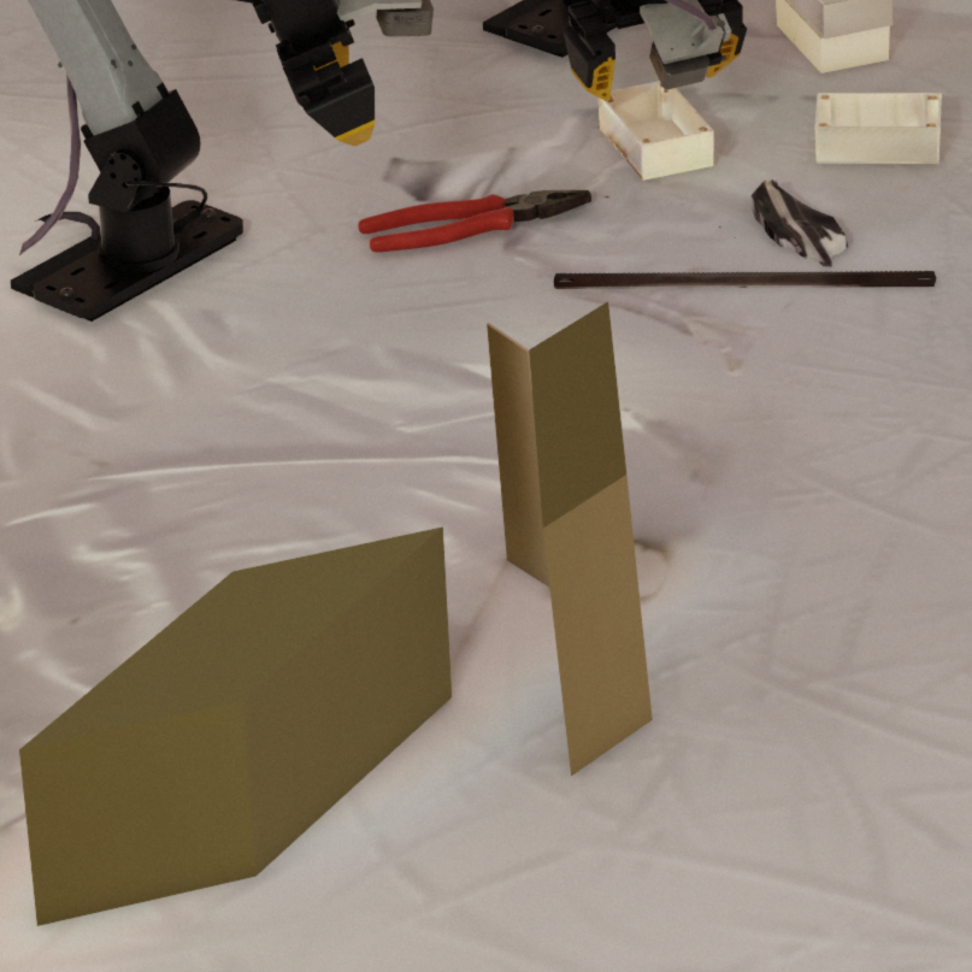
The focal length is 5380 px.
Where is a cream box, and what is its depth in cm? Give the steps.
Pixel: (852, 125)
Edge pixels: (814, 128), (940, 128)
Apparent size = 940 - 814 = 126 px
Real size: about 11.0 cm
Distance from the camera = focal length * real size / apparent size = 5380 * 11.0 / 126 = 469.7 cm
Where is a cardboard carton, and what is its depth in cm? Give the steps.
Pixel: (542, 466)
Edge pixels: (548, 337), (592, 762)
Apparent size = sqrt((592 - 548)^2 + (762 - 337)^2) = 427 px
Real size: about 33.5 cm
Distance from the camera = focal length * real size / apparent size = 5380 * 33.5 / 427 = 422.1 cm
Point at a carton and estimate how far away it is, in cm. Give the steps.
Pixel: (254, 706)
Edge pixels: (160, 631), (317, 819)
Apparent size = sqrt((317 - 160)^2 + (819 - 631)^2) = 245 px
Real size: about 18.4 cm
Distance from the camera = focal length * real size / apparent size = 5380 * 18.4 / 245 = 404.0 cm
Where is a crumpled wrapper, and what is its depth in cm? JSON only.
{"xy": [782, 221], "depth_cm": 464.9}
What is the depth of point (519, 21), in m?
4.987
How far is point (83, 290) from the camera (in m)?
4.575
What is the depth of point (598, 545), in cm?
389.5
